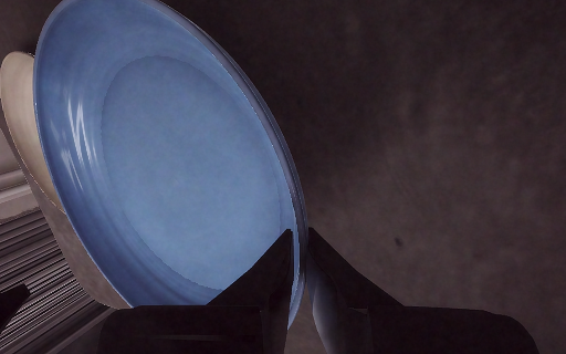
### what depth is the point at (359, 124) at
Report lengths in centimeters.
18.6 cm.

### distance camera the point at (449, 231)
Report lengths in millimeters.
180 mm.

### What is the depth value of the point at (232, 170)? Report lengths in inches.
6.2 in.

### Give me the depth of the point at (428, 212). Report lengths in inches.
7.2 in.

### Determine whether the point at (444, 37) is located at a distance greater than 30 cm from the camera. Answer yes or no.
No.

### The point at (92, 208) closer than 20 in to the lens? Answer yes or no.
Yes.

